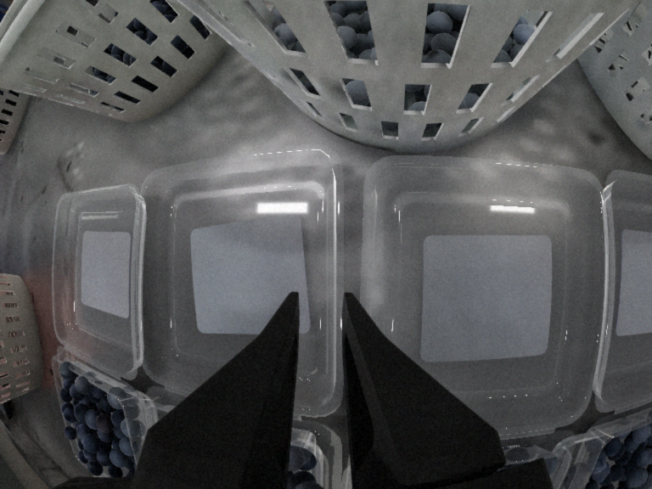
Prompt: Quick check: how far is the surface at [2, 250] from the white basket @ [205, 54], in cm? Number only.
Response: 43.3

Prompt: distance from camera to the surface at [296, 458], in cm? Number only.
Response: 10.5

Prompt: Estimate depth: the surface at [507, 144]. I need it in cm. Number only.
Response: 12.2

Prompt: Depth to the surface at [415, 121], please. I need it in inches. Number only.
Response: 3.5

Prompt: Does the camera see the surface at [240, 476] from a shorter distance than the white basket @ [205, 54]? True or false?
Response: True

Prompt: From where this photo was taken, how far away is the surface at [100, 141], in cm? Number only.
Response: 18.5

